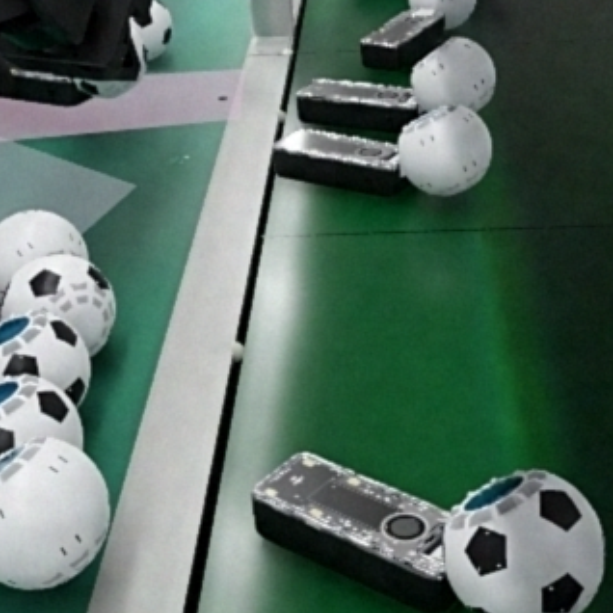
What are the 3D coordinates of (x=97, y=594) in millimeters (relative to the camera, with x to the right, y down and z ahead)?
(-94, 130, 620)

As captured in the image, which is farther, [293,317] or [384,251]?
[384,251]

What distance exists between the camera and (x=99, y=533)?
0.595 meters

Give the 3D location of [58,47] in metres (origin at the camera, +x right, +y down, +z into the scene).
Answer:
(-0.170, -0.178, 0.918)

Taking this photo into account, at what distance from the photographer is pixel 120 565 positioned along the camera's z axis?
63.7 centimetres

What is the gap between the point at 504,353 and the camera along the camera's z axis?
30.97 inches

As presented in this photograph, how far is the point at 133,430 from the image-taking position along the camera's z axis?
0.735 metres

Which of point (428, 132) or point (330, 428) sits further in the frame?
point (428, 132)

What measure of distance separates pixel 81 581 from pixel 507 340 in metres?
0.299

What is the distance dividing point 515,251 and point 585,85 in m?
0.329

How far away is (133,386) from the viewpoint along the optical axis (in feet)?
2.544

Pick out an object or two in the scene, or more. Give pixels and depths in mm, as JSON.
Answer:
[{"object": "white ball fan", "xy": [10, 511], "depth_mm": 573}]

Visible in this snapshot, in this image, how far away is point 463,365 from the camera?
2.553 feet

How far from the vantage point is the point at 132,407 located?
0.756 metres

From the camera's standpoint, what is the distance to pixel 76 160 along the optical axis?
3.557 ft

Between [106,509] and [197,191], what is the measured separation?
0.449 metres

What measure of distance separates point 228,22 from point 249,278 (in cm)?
57.5
